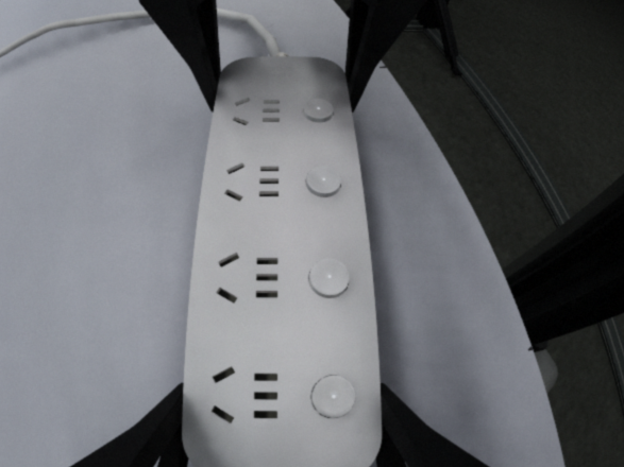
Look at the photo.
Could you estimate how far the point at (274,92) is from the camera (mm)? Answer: 174 millimetres
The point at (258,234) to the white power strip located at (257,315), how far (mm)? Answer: 32 millimetres
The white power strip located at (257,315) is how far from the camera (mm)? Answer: 123 millimetres
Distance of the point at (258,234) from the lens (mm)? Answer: 137 millimetres
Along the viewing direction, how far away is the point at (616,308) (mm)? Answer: 260 millimetres
